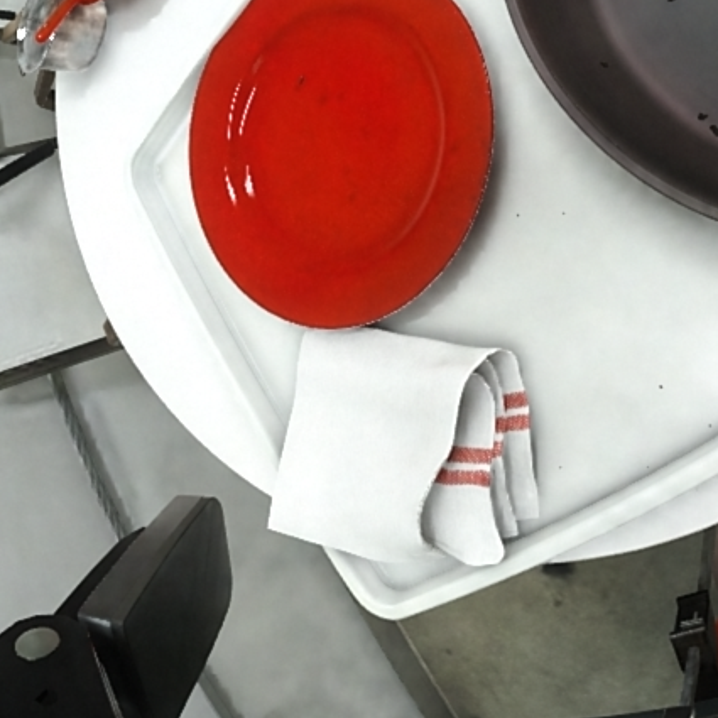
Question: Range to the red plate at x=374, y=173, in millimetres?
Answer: The red plate at x=374, y=173 is at a depth of 386 mm.

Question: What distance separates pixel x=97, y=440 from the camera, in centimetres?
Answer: Measured from the camera, pixel x=97, y=440 is 111.6 cm away.

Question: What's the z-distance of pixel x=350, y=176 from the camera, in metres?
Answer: From where the picture was taken, pixel x=350, y=176 is about 0.397 m away.

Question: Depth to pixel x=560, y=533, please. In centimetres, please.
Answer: Measured from the camera, pixel x=560, y=533 is 34.5 cm away.

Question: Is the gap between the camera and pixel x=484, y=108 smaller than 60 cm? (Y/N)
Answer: Y

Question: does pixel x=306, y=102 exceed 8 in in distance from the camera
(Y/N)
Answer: Y

